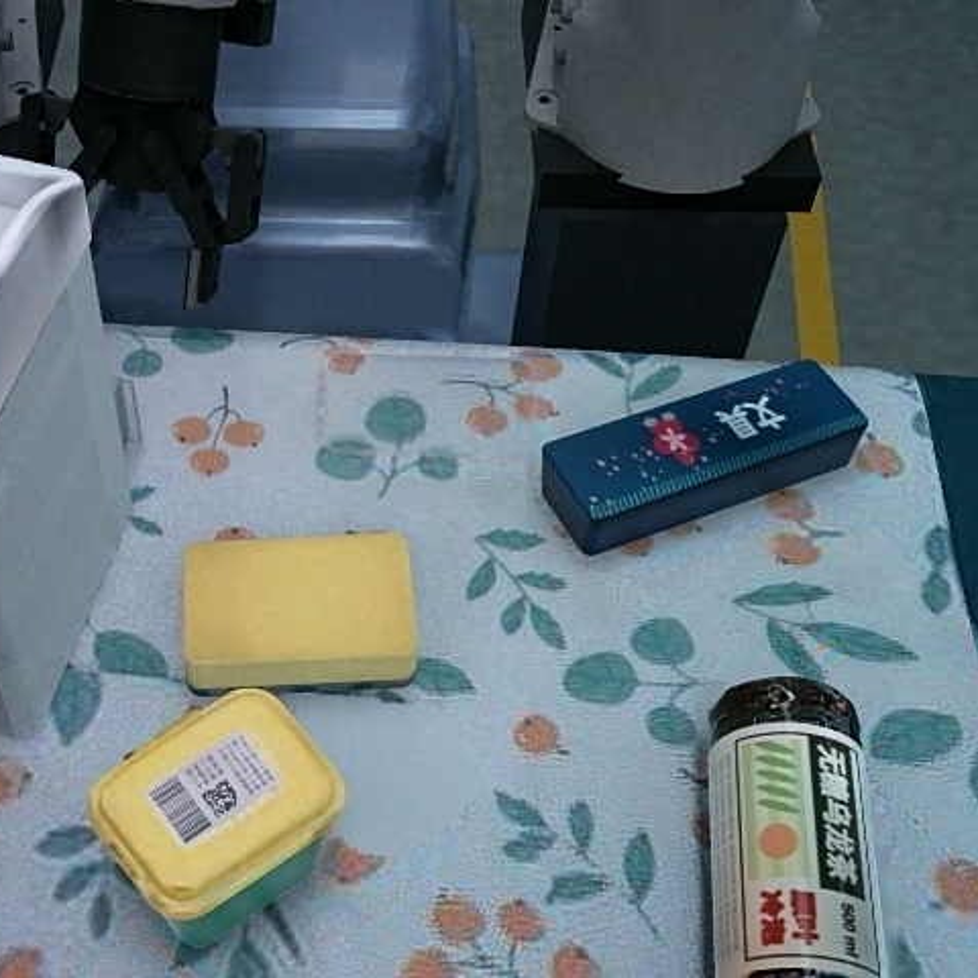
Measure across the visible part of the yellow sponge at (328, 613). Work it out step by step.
Actual size ≈ 11.0 cm
Opposite edges: (183, 620), (415, 609)
Apparent size = √((415 − 183)² + (620 − 609)²) = 232 px
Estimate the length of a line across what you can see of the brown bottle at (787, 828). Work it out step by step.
Actual size ≈ 6.3 cm
Opposite edges: (711, 831), (871, 825)
Apparent size = √((871 − 711)² + (831 − 825)²) = 160 px
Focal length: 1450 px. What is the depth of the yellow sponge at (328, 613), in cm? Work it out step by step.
Distance = focal length × actual size ÷ apparent size = 1450 × 11.0 ÷ 232 = 68.8 cm
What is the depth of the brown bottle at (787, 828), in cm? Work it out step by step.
Distance = focal length × actual size ÷ apparent size = 1450 × 6.3 ÷ 160 = 57.1 cm
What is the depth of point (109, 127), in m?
0.782
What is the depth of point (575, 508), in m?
0.729
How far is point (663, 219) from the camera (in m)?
0.906
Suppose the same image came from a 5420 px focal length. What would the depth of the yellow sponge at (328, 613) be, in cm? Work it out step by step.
Distance = focal length × actual size ÷ apparent size = 5420 × 11.0 ÷ 232 = 257.0 cm
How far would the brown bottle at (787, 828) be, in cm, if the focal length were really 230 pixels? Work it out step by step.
Distance = focal length × actual size ÷ apparent size = 230 × 6.3 ÷ 160 = 9.1 cm
